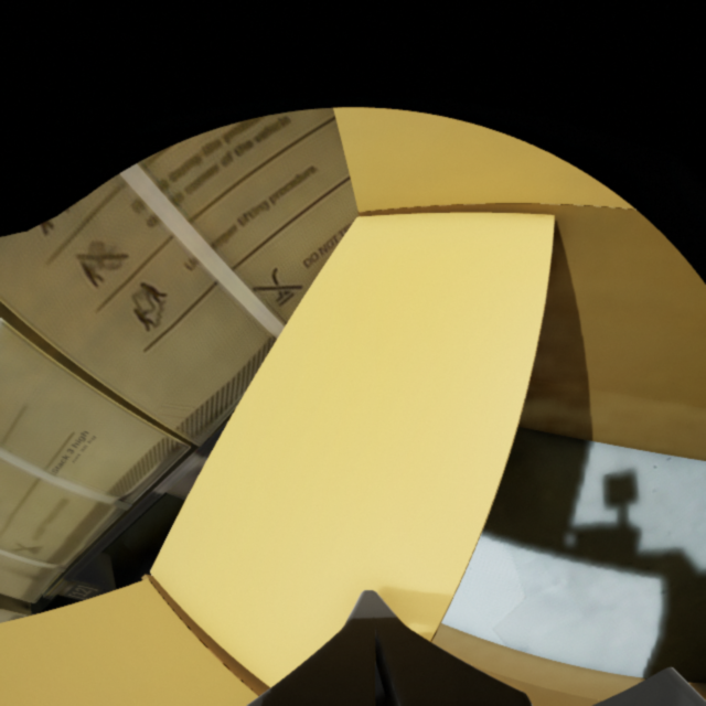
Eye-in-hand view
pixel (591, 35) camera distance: 0.5 inches
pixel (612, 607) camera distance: 9.6 inches
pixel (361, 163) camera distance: 8.6 inches
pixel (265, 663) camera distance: 3.9 inches
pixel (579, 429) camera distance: 14.0 inches
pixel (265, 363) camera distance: 7.6 inches
